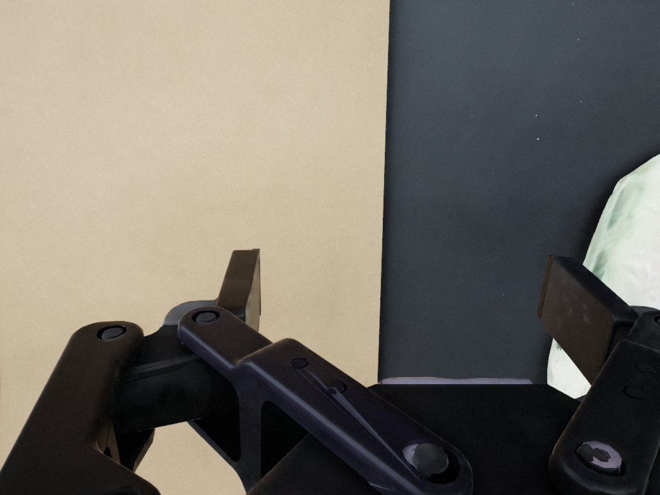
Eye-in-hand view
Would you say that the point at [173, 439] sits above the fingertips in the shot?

no

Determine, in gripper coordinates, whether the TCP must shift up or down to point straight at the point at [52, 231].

down

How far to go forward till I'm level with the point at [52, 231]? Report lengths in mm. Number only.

128

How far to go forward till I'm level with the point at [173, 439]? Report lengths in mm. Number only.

124

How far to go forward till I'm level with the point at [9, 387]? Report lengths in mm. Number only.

124

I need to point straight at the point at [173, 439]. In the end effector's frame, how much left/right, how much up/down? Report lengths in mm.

121 to the left, 185 down

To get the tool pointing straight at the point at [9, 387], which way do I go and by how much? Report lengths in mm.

217 to the left, 139 down

